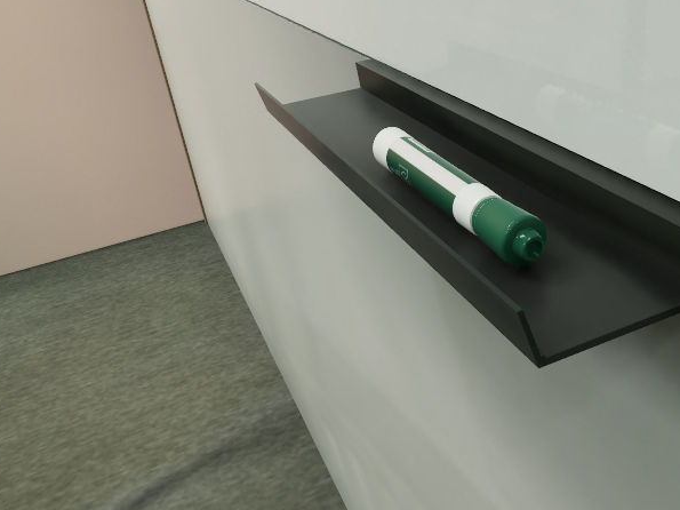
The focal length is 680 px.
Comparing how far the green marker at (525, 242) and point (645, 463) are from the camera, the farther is point (645, 463).
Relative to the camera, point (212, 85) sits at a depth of 125.0 centimetres.
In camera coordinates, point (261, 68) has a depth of 80.2 centimetres.
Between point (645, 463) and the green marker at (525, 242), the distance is 13.7 centimetres.
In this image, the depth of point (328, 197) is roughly 68.2 centimetres.
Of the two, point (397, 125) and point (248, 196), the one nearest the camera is point (397, 125).
